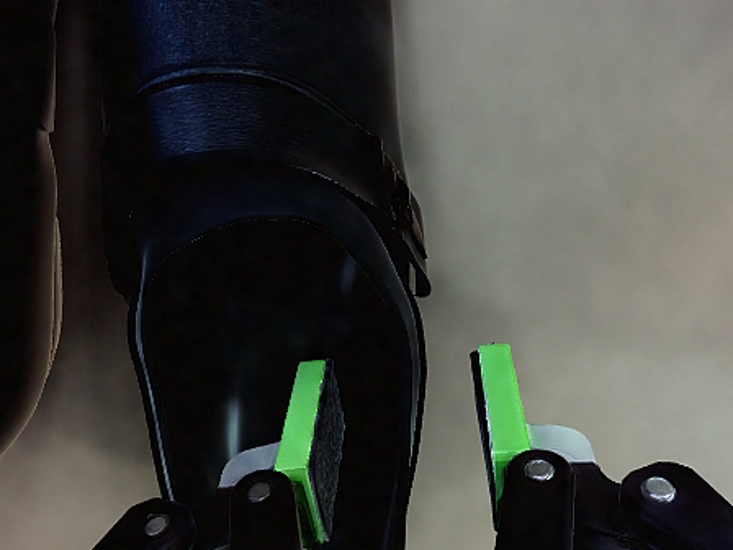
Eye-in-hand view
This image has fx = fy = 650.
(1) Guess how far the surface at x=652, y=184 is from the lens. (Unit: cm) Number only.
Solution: 25.7
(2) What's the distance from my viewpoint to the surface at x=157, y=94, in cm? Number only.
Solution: 13.9
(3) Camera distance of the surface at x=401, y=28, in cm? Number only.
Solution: 22.7
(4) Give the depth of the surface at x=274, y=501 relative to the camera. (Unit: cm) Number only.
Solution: 11.6
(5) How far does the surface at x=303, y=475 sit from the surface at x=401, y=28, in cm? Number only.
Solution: 16.1
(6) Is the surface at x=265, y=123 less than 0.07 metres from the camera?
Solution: No.
